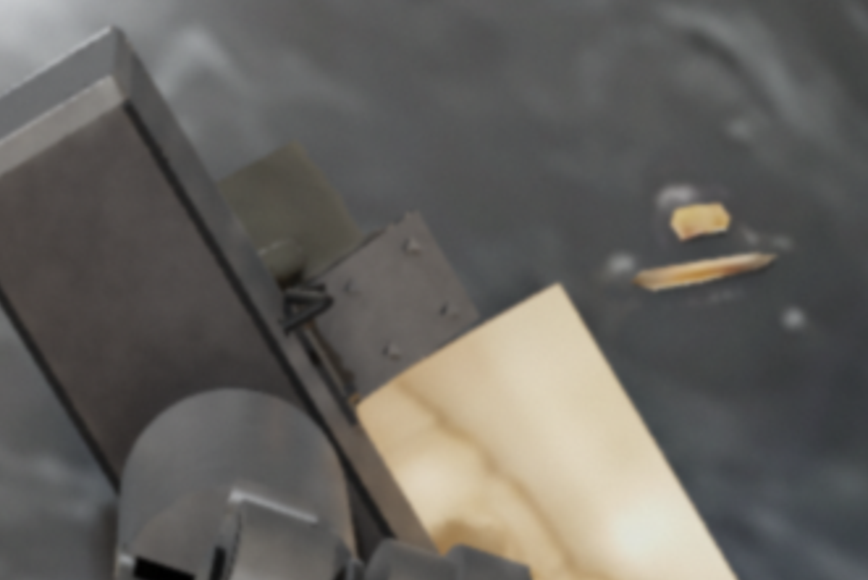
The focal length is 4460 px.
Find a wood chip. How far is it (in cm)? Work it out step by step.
Pixel: (656, 282)
Edges: (630, 283), (773, 259)
Span in pixels = sqrt((773 - 630)^2 + (283 - 259)^2) = 145 px
True span: about 3.7 cm
Depth = focal length * true span / span in pixels = 4460 * 3.7 / 145 = 113.8 cm
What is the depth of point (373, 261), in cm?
94.1
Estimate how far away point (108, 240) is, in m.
0.868
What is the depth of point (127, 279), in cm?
87.0
